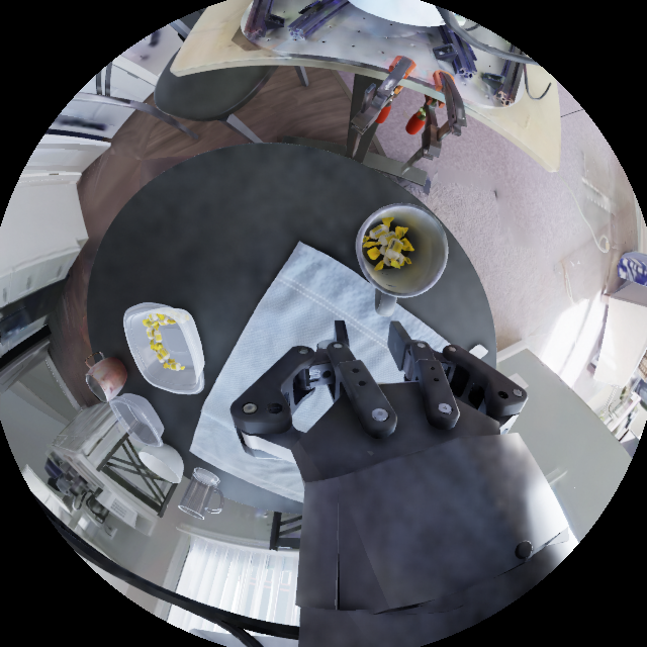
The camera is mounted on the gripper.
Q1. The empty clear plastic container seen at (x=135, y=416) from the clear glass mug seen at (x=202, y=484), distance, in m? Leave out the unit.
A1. 0.294

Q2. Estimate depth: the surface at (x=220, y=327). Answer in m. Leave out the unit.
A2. 0.361

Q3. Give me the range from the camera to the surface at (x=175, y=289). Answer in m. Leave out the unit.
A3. 0.339

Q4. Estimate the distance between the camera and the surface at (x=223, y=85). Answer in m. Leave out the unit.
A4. 0.372

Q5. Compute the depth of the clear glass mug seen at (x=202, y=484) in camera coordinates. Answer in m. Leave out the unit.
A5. 0.528

